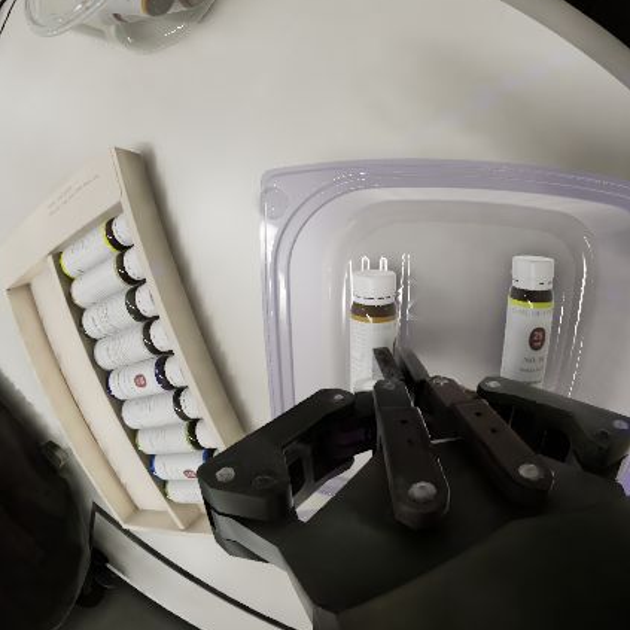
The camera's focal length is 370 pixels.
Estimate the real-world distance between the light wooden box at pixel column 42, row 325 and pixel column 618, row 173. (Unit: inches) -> ~17.3 in
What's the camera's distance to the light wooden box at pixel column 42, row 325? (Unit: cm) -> It's about 27.5 cm away.
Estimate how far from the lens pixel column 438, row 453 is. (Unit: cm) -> Somewhere near 9.1 cm.
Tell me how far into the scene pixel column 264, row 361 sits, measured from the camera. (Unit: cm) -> Roughly 22.5 cm.
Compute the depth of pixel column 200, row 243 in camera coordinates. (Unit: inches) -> It's 8.4 in away.
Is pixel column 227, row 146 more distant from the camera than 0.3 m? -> no
